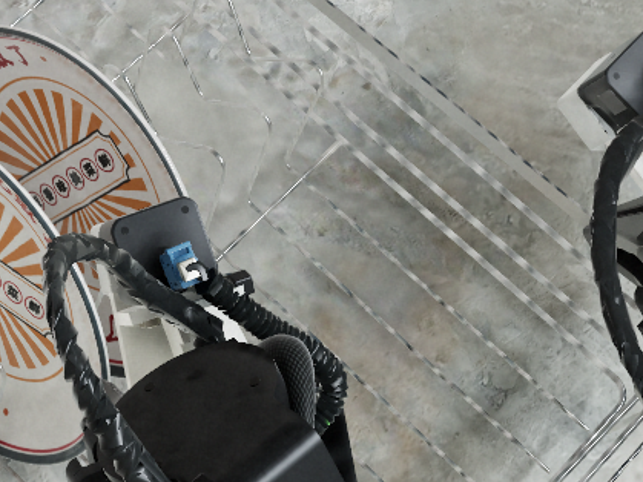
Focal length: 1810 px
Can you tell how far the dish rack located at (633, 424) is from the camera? About 826 mm
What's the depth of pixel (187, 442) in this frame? About 524 mm
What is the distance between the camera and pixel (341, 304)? About 924 mm
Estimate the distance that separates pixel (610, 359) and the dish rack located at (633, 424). About 103 mm
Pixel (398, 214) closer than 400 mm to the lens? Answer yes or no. No
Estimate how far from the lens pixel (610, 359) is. About 927 mm
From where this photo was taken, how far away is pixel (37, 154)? About 835 mm
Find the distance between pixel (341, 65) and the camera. About 977 mm
